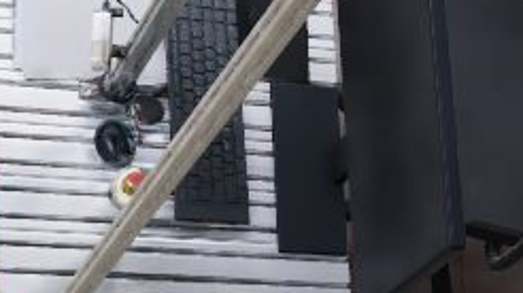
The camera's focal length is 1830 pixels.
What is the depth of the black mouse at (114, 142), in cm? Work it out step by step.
Real size ≈ 6.9 cm
Opposite edges: (114, 119), (114, 167)
Size in the image = 167 - 119 = 48 px
Distance = focal length * real size / size in the image = 1830 * 6.9 / 48 = 263.1 cm
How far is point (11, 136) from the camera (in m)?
2.595
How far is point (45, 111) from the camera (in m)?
2.628
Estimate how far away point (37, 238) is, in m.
2.543
